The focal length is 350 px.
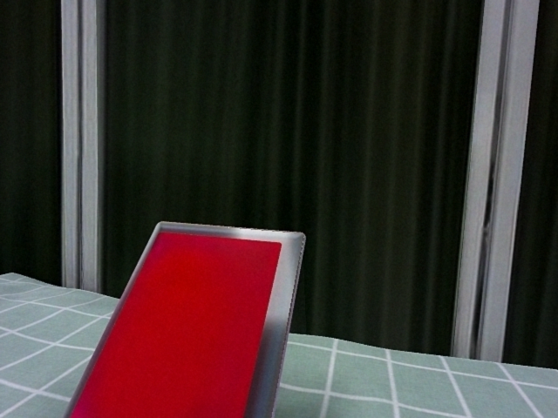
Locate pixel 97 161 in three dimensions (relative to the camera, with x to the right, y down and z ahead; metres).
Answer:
(-0.188, -0.049, 0.366)

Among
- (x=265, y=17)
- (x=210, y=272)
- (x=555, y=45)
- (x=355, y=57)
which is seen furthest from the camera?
(x=555, y=45)

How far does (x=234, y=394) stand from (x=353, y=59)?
0.421m

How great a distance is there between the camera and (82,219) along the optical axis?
366 millimetres

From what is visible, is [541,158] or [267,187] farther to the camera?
[541,158]

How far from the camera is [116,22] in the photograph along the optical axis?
36.4 cm

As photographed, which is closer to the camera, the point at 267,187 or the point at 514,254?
the point at 267,187

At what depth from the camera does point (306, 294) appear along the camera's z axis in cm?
45.9

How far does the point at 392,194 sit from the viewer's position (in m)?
0.484

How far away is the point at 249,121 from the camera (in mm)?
415

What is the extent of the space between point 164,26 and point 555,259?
601 mm

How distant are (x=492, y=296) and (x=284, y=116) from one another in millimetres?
402

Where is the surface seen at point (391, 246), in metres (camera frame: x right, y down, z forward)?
(0.157, 0.053, 0.492)

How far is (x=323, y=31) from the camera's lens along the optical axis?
1.414 feet

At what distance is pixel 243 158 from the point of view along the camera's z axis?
41.8 centimetres

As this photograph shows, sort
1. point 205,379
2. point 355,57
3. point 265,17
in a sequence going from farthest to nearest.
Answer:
point 355,57
point 265,17
point 205,379

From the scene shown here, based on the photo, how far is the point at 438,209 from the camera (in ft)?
1.669

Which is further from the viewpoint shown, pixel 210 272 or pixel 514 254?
pixel 514 254

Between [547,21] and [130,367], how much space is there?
2.097 feet

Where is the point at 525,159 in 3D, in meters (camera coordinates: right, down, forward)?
(0.353, -0.071, 0.506)

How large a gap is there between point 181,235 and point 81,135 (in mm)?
240

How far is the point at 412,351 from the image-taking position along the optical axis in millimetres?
519

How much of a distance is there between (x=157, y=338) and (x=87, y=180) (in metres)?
0.265
